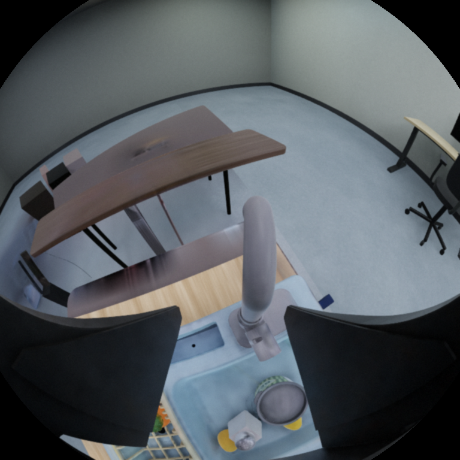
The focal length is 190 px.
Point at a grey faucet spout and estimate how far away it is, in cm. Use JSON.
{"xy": [257, 253], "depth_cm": 9.6}
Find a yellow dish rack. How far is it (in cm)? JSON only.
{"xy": [169, 411], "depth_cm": 14.0}
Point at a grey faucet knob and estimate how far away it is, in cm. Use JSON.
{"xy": [267, 345], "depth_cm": 15.5}
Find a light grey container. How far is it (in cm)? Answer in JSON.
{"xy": [242, 425], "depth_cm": 13.8}
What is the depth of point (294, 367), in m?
0.216
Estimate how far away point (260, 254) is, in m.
0.095
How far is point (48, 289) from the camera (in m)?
0.569
